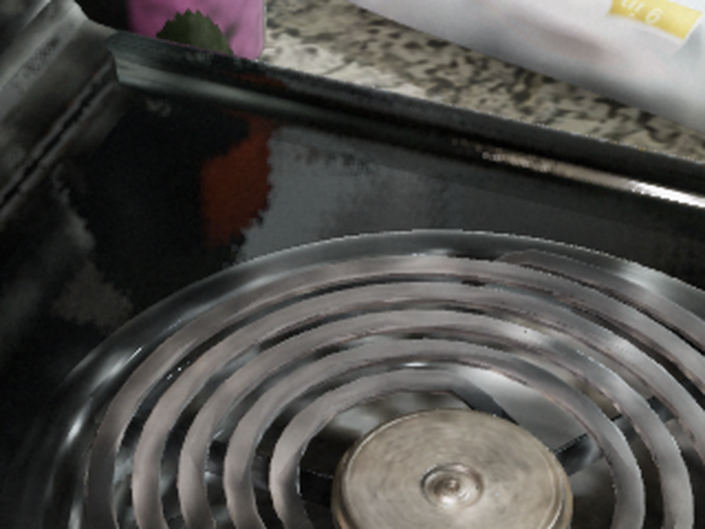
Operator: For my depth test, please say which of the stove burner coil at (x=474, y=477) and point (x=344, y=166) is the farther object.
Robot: Point (x=344, y=166)
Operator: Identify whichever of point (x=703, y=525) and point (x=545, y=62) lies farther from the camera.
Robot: Point (x=545, y=62)
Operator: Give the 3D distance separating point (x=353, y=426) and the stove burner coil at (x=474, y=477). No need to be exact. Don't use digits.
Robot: Nine centimetres
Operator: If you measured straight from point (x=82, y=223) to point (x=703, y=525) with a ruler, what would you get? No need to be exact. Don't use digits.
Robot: Twenty-one centimetres
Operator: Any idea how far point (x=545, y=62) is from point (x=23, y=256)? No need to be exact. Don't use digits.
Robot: Twenty-four centimetres
